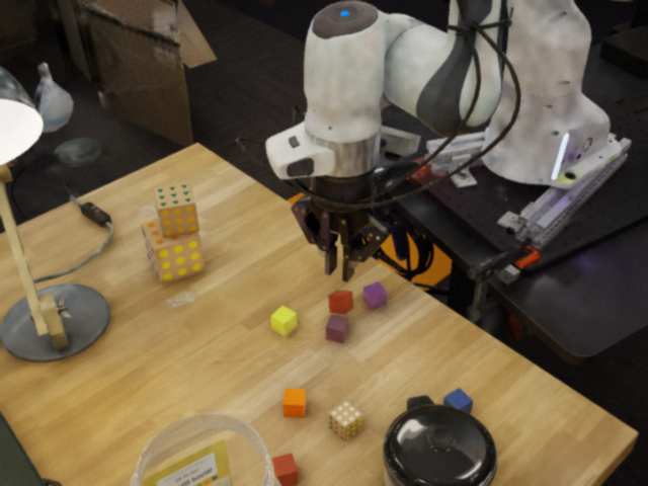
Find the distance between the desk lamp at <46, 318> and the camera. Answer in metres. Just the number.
0.996
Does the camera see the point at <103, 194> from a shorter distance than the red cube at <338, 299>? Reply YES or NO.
NO
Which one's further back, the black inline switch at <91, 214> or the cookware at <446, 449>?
black inline switch
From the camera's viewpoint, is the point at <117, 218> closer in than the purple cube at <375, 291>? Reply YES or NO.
NO
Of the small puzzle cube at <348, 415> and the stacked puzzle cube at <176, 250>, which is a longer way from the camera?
stacked puzzle cube
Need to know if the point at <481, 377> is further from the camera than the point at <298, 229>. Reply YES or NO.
NO
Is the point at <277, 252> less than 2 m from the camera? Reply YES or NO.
YES
